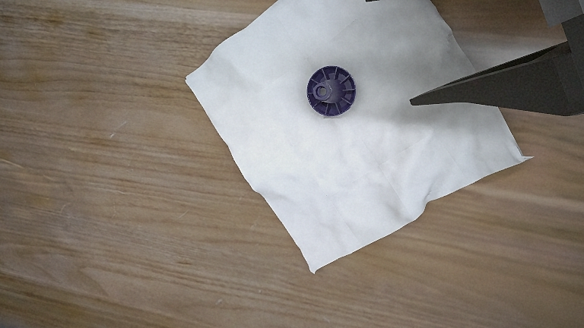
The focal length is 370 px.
Q1. Between the spot at pixel <71, 174> and the dark purple plastic knob located at <338, 97>, what's the distance in inches? Just the number.
A1. 10.7

Q2. I'd like the distance from the camera to the spot at pixel <541, 203>. Give it in inches. Just the number.
A2. 10.6

Q3. Say the depth of the dark purple plastic knob located at <338, 97>. Give it in inches. Just the number.
A3. 10.3

Q4. i need the depth for the spot at pixel <71, 174>
Give it in inches. Just the number.
A4. 14.3

Q5. Which has the larger distance to the camera, the spot at pixel <561, 79> or the spot at pixel <474, 279>?
A5. spot at pixel <474, 279>

